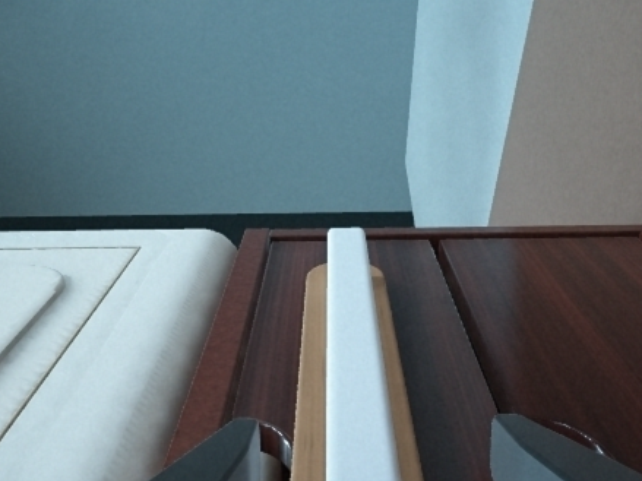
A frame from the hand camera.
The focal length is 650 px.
The depth of the point at [418, 123] is 51.7 in.
Between the point at [151, 338] and the point at [489, 151], the object deeper in the scene is the point at [489, 151].
From the look of it, the point at [120, 272] is 10.7 in from the camera.
The point at [220, 401] lies at roughly 7.6 in from the camera.
